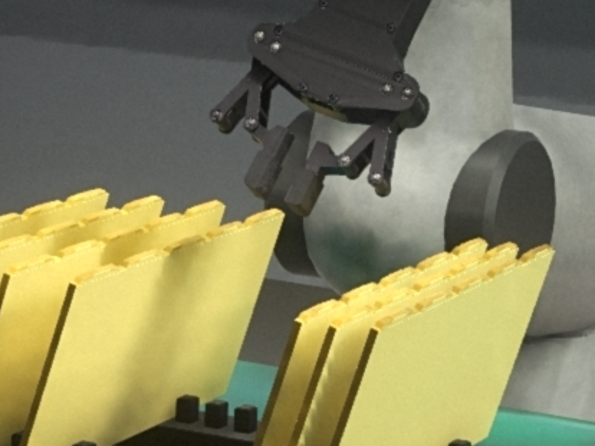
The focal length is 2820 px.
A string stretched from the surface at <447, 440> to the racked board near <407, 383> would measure 10 cm.
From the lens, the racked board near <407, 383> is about 127 cm away.
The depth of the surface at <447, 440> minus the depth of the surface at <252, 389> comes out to -24 cm.
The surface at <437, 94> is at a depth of 165 cm.
